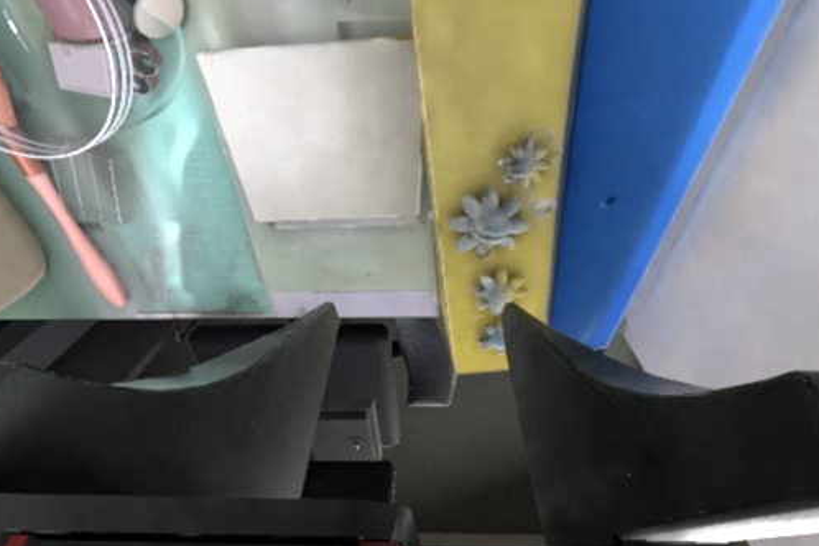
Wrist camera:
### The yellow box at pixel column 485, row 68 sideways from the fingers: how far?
2.7 cm to the right

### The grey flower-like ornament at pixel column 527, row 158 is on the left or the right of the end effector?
right

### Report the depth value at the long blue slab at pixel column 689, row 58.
15.0 cm

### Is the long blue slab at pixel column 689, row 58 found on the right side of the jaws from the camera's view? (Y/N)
Y

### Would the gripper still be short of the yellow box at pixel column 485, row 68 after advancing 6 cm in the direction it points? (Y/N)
Y

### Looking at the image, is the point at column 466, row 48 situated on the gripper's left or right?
right

